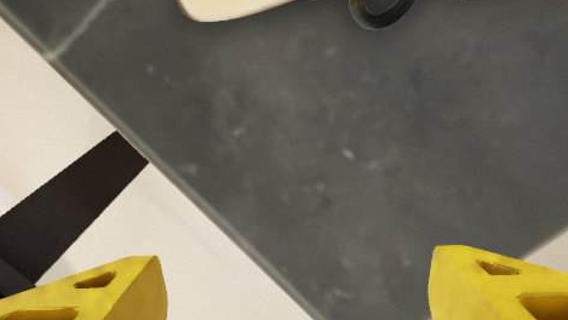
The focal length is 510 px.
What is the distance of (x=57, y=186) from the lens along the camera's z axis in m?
0.364

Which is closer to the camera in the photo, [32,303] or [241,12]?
[32,303]

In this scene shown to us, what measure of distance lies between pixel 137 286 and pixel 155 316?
1.2cm

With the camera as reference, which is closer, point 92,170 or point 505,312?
point 505,312

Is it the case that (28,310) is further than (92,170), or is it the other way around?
(92,170)

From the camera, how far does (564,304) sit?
7.4 cm

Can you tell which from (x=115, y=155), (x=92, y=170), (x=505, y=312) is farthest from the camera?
(x=115, y=155)

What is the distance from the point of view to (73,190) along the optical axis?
1.223ft

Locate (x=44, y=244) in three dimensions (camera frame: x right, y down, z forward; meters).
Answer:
(-0.148, 0.052, 0.320)

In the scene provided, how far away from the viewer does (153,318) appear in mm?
92

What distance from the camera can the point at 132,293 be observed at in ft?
0.269

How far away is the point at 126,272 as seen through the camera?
8.5 cm

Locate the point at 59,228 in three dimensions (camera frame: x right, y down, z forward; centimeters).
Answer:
(-14.7, 4.5, 33.8)

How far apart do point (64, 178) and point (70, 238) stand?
55 mm

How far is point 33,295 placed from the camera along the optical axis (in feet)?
0.258

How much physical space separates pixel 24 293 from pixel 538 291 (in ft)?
0.249

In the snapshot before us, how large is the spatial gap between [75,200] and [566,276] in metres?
0.347

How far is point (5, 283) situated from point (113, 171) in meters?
0.172

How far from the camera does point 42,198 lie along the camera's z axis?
0.346m

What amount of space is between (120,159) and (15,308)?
1.258 feet

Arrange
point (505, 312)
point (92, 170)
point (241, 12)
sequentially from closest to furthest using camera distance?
point (505, 312), point (241, 12), point (92, 170)

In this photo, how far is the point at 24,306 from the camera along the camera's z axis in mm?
75

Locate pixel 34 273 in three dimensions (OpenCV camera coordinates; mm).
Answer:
(-144, 65, 300)
